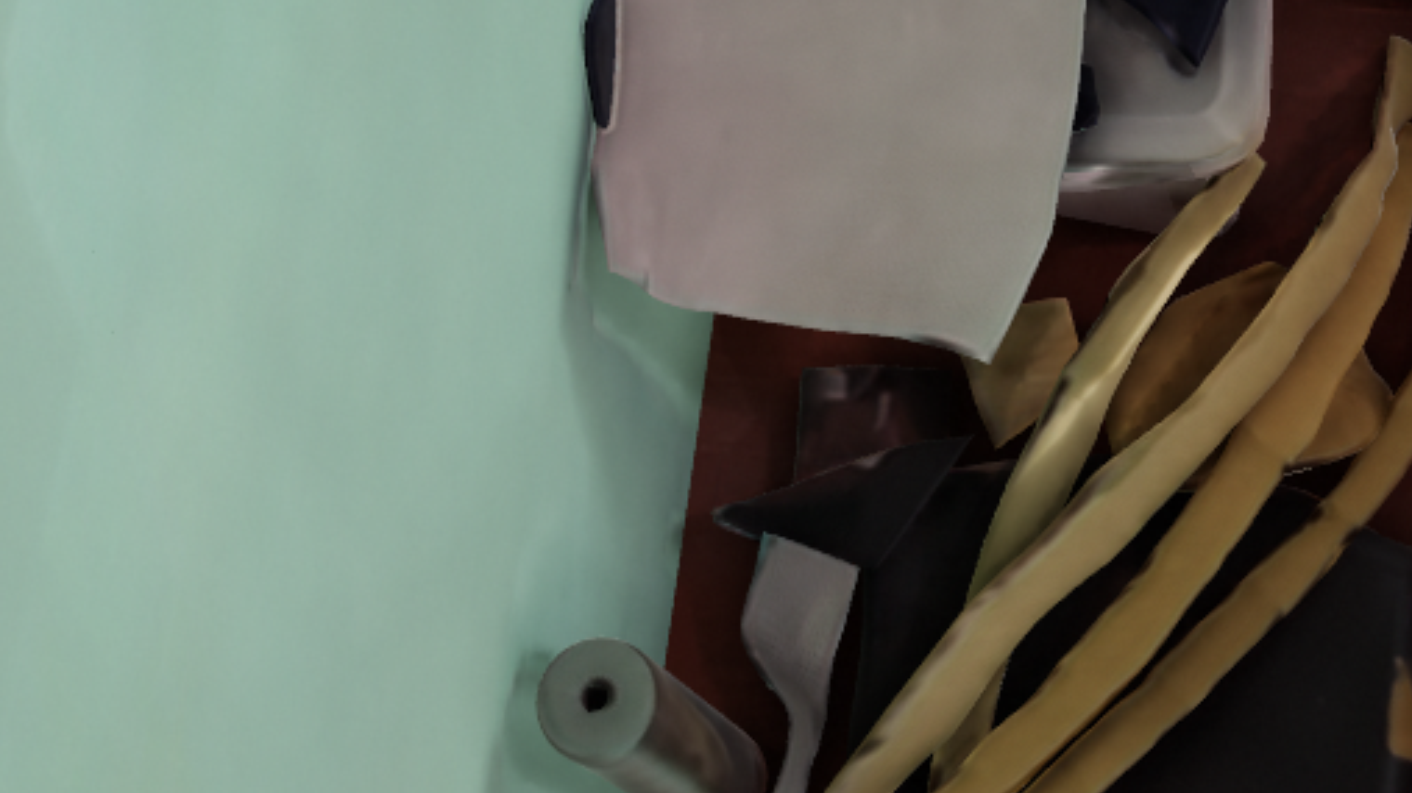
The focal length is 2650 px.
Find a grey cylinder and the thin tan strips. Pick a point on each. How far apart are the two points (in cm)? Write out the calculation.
Grey cylinder: pixel (644, 755), depth ≈ 81.3 cm
Thin tan strips: pixel (1307, 396), depth ≈ 87.6 cm
Offset across the image ≈ 24.0 cm
Depth offset = 87.6 − 81.3 = 6.3 cm
Total distance = √(offset across the image² + depth offset²) = √(24.0² + 6.3²) = 24.8 cm
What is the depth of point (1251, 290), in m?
0.903
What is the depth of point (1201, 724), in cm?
88.6
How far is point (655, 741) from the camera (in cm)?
81.2
